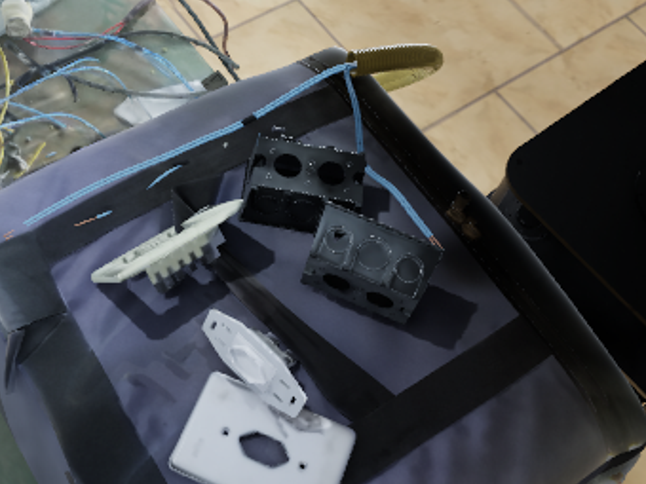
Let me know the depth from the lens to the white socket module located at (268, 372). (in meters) 0.714 m.
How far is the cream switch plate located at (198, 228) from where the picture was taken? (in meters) 0.728 m.
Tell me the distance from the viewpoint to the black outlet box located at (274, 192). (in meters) 0.780 m.
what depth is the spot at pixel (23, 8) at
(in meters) 1.290 m.
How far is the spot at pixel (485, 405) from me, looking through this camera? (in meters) 0.767 m.
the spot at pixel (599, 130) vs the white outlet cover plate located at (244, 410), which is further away The spot at pixel (599, 130).
